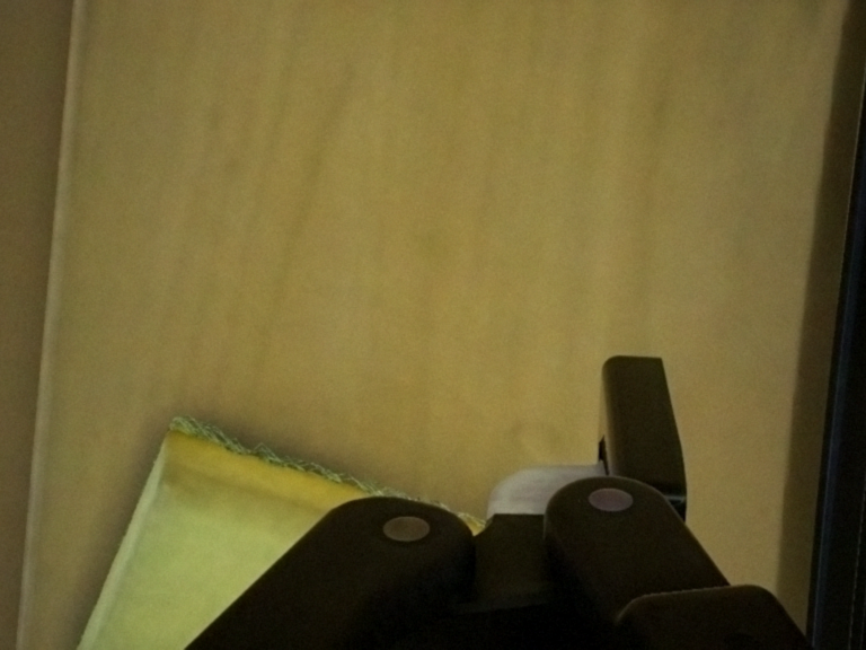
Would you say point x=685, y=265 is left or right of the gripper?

Left

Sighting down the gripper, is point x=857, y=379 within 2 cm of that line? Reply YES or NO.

YES

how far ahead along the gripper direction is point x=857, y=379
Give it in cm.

~2.1 cm

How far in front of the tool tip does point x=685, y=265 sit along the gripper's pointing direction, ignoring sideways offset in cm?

~6.1 cm

